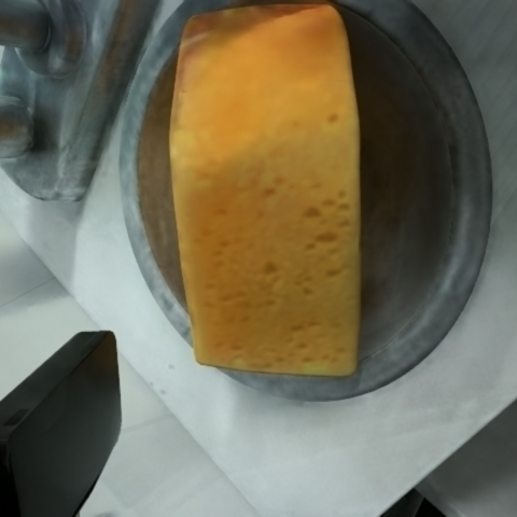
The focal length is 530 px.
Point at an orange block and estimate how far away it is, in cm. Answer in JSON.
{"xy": [254, 211], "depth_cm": 14.9}
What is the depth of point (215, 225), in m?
0.153
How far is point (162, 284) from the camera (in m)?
0.242
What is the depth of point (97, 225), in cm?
26.0
